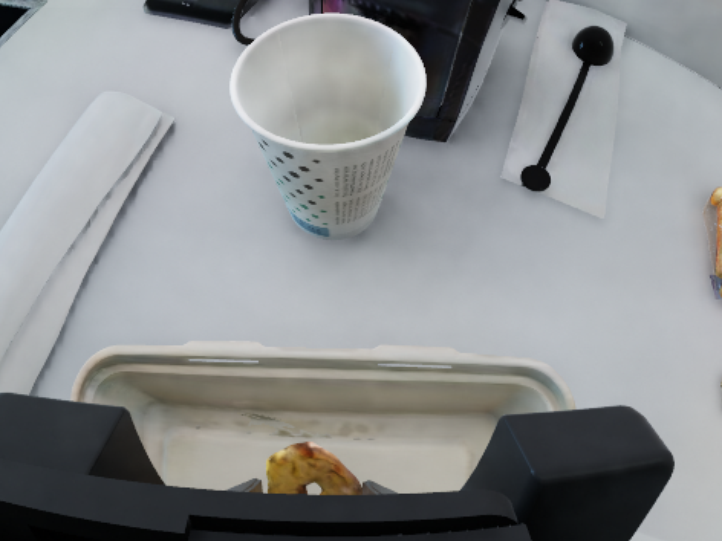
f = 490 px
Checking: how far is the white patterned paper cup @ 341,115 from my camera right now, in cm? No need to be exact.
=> Roughly 29 centimeters from the viewpoint.
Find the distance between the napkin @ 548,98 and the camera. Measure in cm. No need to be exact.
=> Around 36 centimeters.
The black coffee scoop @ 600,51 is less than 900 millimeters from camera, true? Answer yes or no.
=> Yes
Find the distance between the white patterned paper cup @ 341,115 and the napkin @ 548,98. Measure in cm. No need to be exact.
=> 18 centimeters or so.
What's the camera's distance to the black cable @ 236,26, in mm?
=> I'd estimate 346 millimeters.
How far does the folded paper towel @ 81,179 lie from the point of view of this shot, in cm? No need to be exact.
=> Depth: 30 centimeters.
